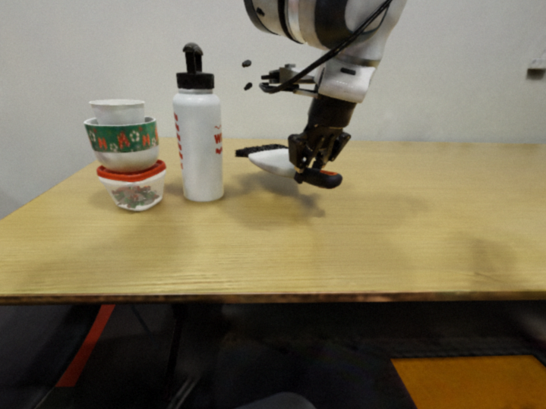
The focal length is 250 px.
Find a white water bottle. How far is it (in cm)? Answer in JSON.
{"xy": [208, 185], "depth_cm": 52.7}
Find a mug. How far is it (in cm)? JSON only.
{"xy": [134, 149], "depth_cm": 43.5}
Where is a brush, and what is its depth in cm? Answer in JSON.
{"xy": [269, 153], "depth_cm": 59.6}
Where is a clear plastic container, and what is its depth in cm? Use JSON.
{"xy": [136, 196], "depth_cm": 47.9}
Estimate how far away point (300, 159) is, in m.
0.465
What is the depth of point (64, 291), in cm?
32.3
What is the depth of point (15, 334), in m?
0.569
